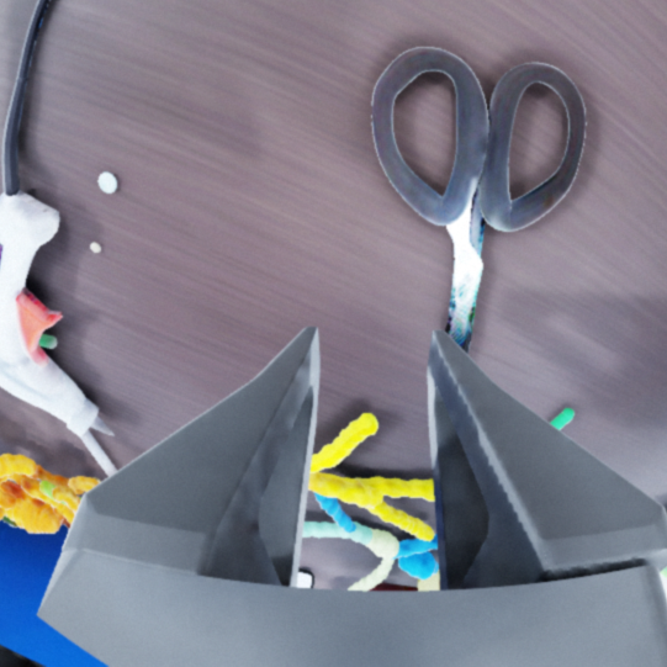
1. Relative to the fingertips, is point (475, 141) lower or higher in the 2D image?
Higher.
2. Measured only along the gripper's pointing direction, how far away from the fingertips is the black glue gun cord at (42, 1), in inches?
2.0 inches.
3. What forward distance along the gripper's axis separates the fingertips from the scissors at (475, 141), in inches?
1.8 inches.
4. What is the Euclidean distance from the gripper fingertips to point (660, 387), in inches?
6.8 inches.
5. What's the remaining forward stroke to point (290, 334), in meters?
0.054 meters.
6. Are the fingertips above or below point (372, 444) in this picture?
Above.
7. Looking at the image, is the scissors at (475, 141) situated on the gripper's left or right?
Right.
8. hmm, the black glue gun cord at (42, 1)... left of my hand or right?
Left.
